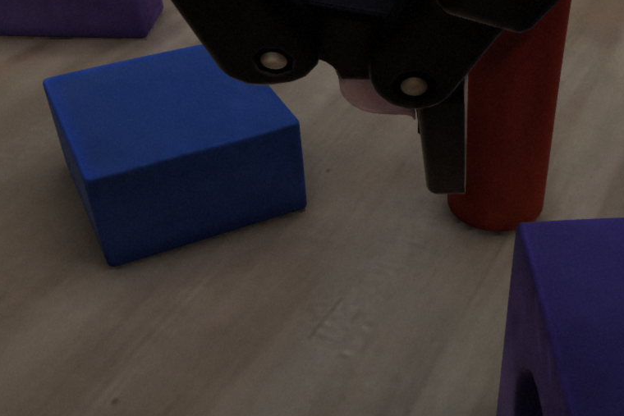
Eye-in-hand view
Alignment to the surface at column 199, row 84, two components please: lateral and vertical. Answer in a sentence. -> In the wrist camera view, aligning the jaws with the surface at column 199, row 84 takes a move of 4.8 inches to the left and 3.7 inches up.
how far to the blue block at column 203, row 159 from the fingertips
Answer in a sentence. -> The blue block at column 203, row 159 is located 6.6 inches from the end effector's fingertips.
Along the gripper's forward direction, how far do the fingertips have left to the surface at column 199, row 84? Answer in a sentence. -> Counting only the direction the gripper points, the surface at column 199, row 84 is ahead of the jaw tips by 5.0 inches.
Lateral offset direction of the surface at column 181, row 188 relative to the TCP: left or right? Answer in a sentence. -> Aligning the TCP with the surface at column 181, row 188 requires a shift to the left.
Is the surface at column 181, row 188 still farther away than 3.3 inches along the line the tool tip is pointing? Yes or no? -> yes
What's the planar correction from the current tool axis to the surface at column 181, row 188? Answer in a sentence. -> In the end effector's frame, pointing the fingers straight at the surface at column 181, row 188 calls for a shift of 4.8 inches to the left and 1.8 inches up.
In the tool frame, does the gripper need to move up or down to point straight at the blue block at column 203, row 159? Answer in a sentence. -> In the tool frame, pointing straight at the blue block at column 203, row 159 requires the gripper to move up.
